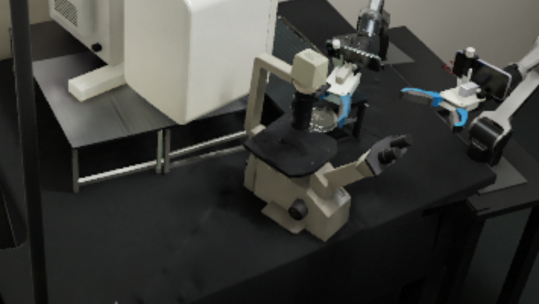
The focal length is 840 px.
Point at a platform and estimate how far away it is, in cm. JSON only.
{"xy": [64, 53], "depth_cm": 240.0}
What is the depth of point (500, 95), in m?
2.029
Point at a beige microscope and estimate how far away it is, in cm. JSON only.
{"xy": [292, 167], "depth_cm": 199.6}
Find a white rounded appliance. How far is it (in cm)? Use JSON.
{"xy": [202, 47], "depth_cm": 201.1}
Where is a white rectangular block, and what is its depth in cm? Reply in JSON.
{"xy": [93, 82], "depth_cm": 222.5}
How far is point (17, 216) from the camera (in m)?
2.092
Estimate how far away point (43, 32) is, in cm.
248.9
